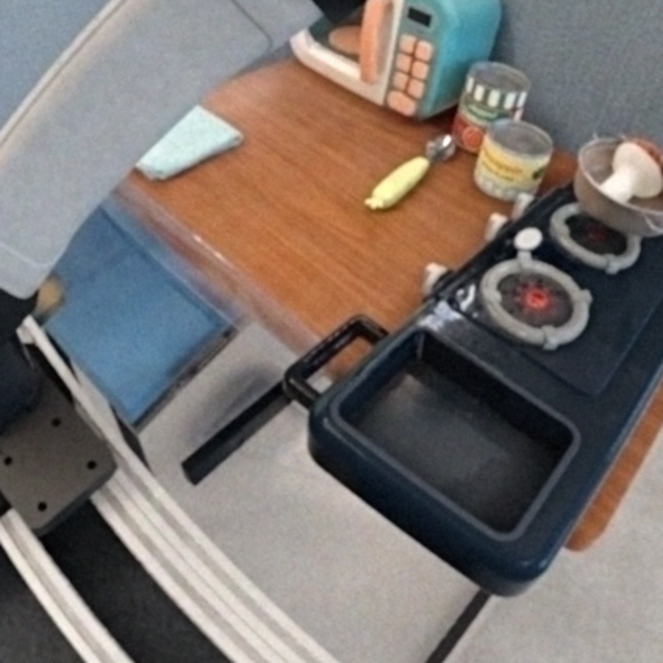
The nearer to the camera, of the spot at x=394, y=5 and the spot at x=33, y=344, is the spot at x=33, y=344.
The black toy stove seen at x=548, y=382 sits 16 inches from the camera.
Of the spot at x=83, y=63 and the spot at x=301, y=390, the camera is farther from the spot at x=301, y=390.
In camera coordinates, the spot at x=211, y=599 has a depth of 13 inches.
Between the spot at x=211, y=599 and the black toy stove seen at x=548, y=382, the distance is 10 inches.
